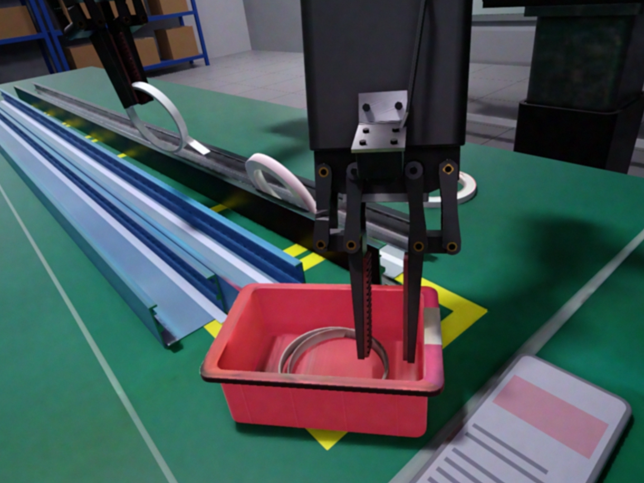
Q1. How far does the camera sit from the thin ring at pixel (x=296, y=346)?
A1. Close to 34.4 centimeters.

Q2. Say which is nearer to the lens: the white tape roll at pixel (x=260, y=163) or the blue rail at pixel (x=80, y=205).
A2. The white tape roll is nearer the lens.

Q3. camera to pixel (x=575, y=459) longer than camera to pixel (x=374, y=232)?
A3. No

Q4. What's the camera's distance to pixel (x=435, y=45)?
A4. I'd say 23.8 centimeters.

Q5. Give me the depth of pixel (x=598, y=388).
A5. I'd estimate 28.1 centimeters.

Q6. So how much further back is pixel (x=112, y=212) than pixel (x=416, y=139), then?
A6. Pixel (x=112, y=212) sits 34.8 centimeters further back.

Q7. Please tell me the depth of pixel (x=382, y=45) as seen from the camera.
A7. About 24.3 centimeters.

